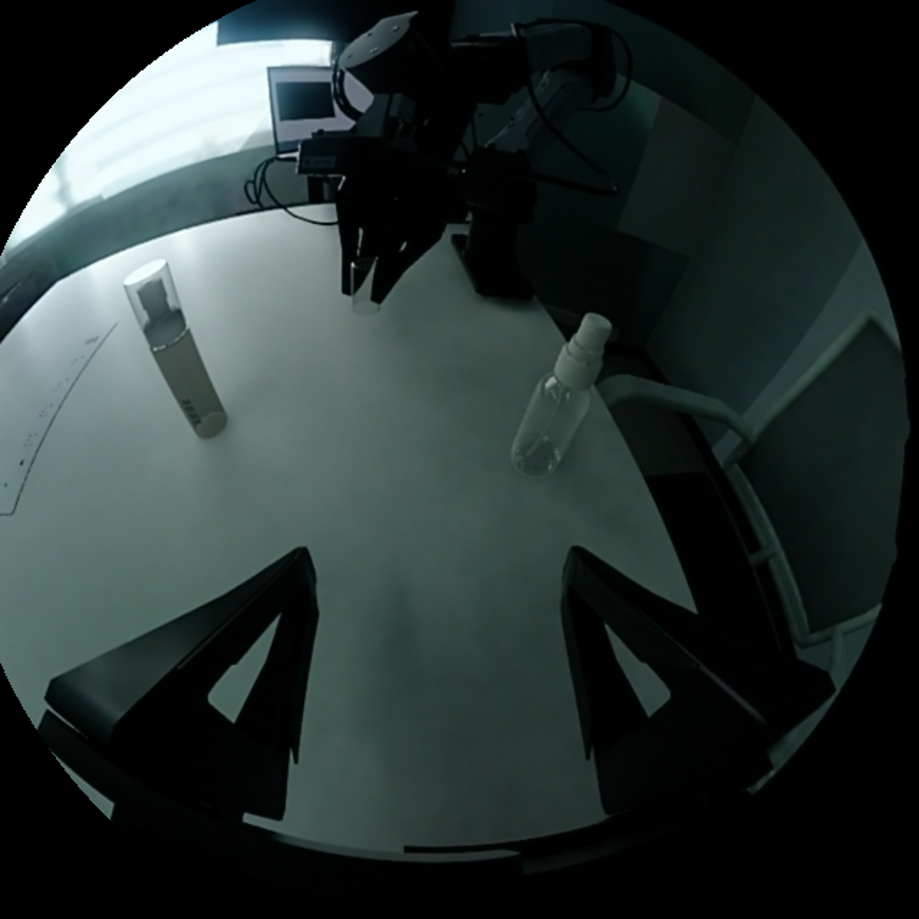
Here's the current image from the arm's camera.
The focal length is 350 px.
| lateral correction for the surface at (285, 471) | Left. |
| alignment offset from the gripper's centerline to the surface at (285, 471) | 98 mm left, 27 mm down. |
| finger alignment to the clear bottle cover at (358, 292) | 59 mm left, 76 mm up. |
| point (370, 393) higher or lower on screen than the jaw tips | Higher. |
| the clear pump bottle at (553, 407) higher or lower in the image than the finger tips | Higher. |
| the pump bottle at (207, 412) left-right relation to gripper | Left. |
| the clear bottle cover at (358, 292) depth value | 232 mm. |
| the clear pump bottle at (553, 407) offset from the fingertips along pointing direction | 91 mm. |
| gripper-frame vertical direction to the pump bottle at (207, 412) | Up. |
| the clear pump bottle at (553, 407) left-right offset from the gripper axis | 60 mm right. |
